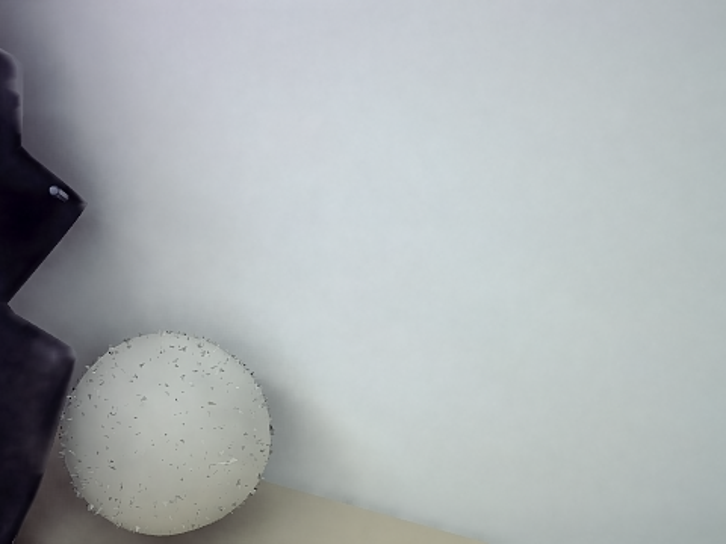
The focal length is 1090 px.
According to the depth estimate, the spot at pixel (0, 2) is 22.2 centimetres from the camera.
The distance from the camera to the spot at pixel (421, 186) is 20.1 centimetres.
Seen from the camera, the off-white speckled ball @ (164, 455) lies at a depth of 19.3 centimetres.
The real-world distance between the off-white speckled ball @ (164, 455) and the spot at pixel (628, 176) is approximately 9.4 centimetres.
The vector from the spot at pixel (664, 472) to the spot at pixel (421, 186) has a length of 7.0 centimetres.
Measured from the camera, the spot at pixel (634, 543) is 21.0 centimetres away.
